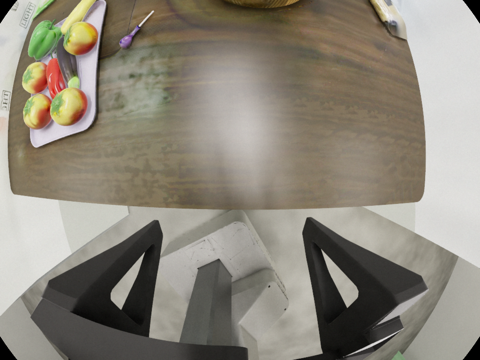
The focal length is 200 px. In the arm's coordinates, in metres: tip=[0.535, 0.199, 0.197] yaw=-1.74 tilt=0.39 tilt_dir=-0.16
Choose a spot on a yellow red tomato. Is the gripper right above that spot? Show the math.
Yellow red tomato: pixel (77, 42)
Where the gripper would land: (232, 181)
Offset right in the image ≈ -0.273 m
Offset up in the image ≈ 0.246 m
Image right, in the arm's axes = (cos(yaw), sin(yaw)) = (cos(-1.74), sin(-1.74)) = (-0.168, -0.986)
Image up, in the arm's axes = (-sin(yaw), cos(yaw)) = (0.986, -0.168)
Move = offset right × image right + offset up × image up = -0.273 × (-0.168, -0.986) + 0.246 × (0.986, -0.168) = (0.288, 0.228) m
Target = tip + move = (0.535, 0.199) + (0.288, 0.228) = (0.823, 0.427) m
Distance to move = √(0.288² + 0.228²) = 0.367 m
Lined up (within 0.02 m)? 0.367 ≥ 0.02, so no
